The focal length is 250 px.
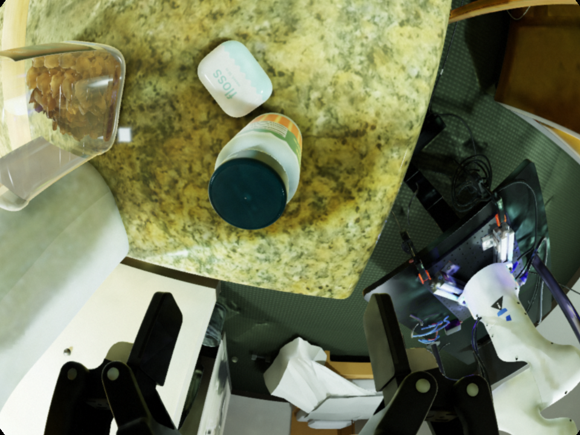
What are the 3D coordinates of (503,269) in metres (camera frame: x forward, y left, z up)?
(0.456, -0.545, -0.133)

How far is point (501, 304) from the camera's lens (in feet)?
1.31

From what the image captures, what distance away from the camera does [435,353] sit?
767 millimetres

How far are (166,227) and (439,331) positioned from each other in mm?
973

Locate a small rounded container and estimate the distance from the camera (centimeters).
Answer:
(234, 75), 15.8 centimeters

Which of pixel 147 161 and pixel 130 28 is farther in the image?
pixel 147 161

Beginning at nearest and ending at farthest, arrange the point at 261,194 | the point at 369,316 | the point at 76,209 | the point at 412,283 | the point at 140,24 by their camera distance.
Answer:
the point at 369,316, the point at 261,194, the point at 140,24, the point at 76,209, the point at 412,283

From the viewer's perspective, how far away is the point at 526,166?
1.288ft

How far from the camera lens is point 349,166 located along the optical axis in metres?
0.21

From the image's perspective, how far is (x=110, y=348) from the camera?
0.222ft

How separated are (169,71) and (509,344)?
0.72 metres

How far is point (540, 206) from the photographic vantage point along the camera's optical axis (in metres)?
0.44

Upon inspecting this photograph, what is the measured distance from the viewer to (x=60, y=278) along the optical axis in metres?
0.16

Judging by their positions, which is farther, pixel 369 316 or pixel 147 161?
pixel 147 161

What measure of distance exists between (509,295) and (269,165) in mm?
637

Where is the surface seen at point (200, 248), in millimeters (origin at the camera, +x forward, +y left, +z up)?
(282, 108, -37)

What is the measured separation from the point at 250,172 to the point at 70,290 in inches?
9.26

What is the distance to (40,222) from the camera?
0.14m
